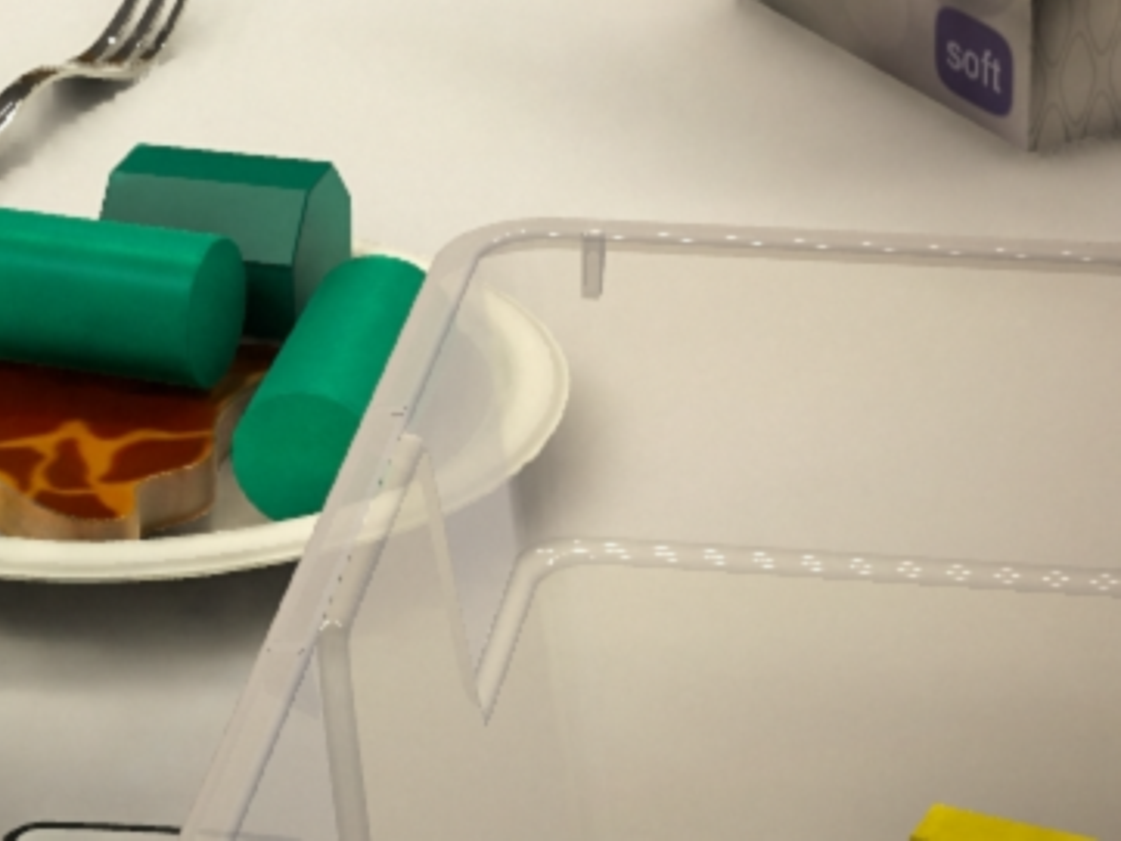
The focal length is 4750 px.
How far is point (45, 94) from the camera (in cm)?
105.4
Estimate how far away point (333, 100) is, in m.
1.04
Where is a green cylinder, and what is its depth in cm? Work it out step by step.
Position in the image: (82, 305)
Edges: (59, 369), (81, 217)
Apparent span = √((81 − 59)² + (369 − 217)²) = 154 px
Real span ≈ 2.8 cm
Depth = focal length × real span ÷ apparent span = 4750 × 2.8 ÷ 154 = 86.4 cm
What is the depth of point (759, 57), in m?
1.05
